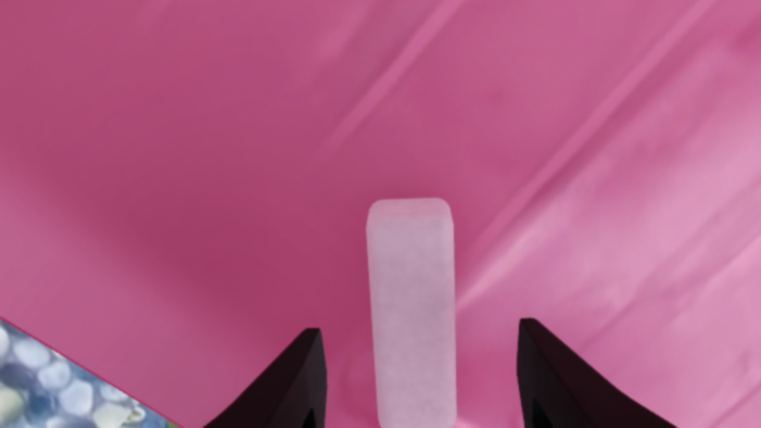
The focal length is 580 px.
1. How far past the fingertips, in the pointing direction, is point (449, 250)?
6 millimetres
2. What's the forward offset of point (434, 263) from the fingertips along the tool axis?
5 millimetres
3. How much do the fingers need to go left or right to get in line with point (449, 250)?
Right by 6 millimetres
